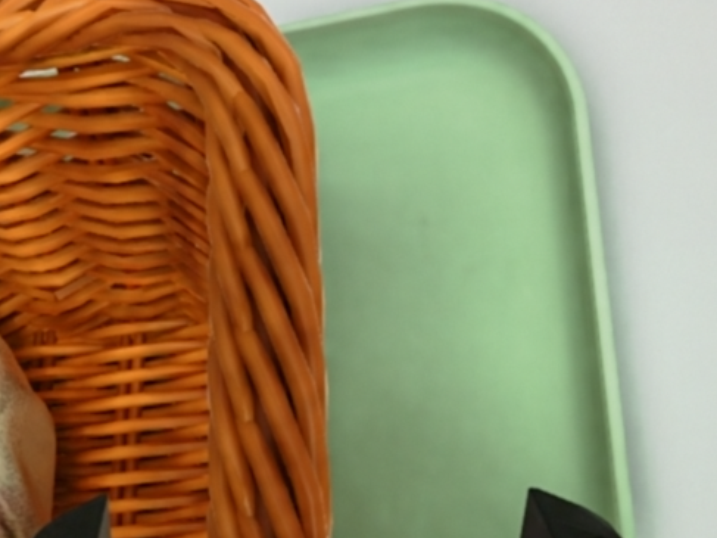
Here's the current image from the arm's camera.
Input: distance from point (639,239) to point (417,158)?
Options: 24 millimetres | 51 millimetres | 11 millimetres | 110 millimetres
Output: 51 millimetres
Input: Find the real distance, not the image one, between point (692,375) and point (387,143).
Options: 355 millimetres | 83 millimetres | 135 millimetres | 219 millimetres
Output: 83 millimetres
Input: Given point (455,105) and point (267,111), return the one farther from the camera.
Options: point (455,105) | point (267,111)
Output: point (455,105)
